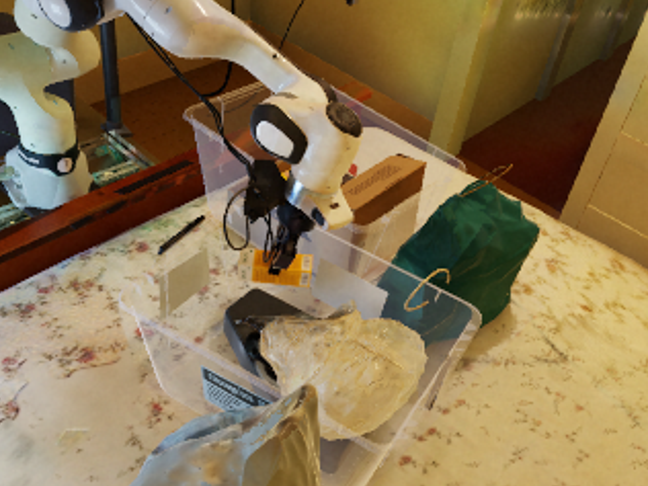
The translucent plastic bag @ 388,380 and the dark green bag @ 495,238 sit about 0.4 m from each other.
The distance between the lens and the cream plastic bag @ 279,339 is 1.3 m.
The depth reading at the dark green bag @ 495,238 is 1.4 m.
